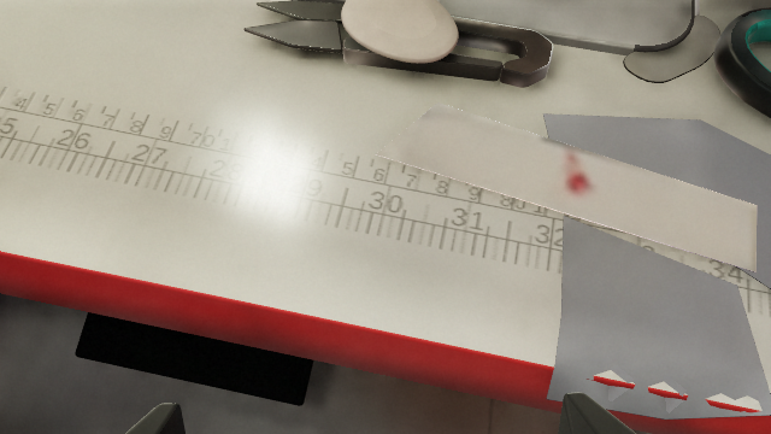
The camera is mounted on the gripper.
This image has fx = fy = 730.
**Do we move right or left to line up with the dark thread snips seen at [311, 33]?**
The answer is left.

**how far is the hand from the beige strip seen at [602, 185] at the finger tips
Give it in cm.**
13.8 centimeters from the fingertips.

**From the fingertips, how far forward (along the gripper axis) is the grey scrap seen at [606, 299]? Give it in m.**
0.086 meters forward.

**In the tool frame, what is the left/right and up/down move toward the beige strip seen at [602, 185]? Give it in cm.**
The alignment correction needed for the beige strip seen at [602, 185] in the gripper's frame is 7.2 centimeters right and 1.8 centimeters down.

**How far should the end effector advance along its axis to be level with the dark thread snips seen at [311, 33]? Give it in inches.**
6.5 inches in the pointing direction.

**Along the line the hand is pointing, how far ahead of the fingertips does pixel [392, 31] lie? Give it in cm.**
Something like 15.4 centimeters.

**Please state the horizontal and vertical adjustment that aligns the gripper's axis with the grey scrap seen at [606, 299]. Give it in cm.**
The sideways and vertical offset from the gripper's axis to the grey scrap seen at [606, 299] is 6.7 centimeters right and 3.8 centimeters down.

